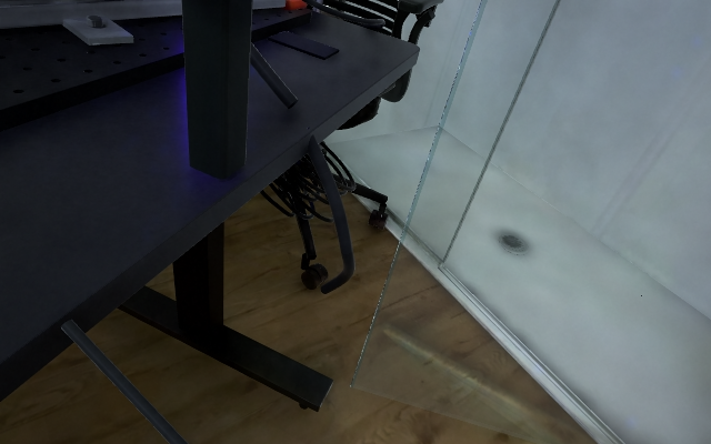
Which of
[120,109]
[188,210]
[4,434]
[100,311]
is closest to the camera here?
[100,311]

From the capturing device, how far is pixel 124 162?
265 mm

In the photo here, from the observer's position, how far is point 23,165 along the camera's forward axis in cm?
24.5

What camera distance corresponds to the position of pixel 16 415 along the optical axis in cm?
83.2

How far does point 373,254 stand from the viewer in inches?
53.88

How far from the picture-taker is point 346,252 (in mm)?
389

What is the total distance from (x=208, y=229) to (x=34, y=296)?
0.090m

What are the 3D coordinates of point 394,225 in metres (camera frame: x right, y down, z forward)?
(0.131, 0.013, 1.484)

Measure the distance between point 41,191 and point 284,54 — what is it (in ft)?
0.932

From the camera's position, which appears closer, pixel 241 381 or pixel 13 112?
pixel 13 112

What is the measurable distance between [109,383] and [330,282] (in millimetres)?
702

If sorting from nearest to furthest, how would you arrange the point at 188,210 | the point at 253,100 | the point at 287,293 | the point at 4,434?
the point at 188,210, the point at 253,100, the point at 4,434, the point at 287,293

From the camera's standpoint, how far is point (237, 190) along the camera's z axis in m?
0.268

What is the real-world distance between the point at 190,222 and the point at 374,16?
1.087 m

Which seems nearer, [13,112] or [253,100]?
[13,112]

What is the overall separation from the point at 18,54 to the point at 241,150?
0.192 m

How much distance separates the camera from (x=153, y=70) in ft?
1.164

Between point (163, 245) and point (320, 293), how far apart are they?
3.282ft

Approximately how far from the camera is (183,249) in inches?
9.46

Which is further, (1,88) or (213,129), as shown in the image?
(1,88)

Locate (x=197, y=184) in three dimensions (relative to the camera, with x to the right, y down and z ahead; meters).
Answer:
(-0.093, -0.022, 0.261)

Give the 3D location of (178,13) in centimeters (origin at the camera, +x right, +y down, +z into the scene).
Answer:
(-17.1, -20.1, 43.1)

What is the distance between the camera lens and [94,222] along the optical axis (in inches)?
8.75
